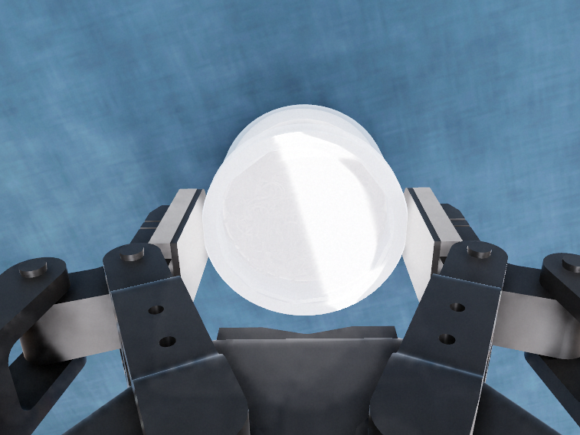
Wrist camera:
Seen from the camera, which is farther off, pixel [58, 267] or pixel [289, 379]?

pixel [58, 267]

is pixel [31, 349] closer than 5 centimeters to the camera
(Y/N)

N

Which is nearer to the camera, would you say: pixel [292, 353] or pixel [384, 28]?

pixel [292, 353]

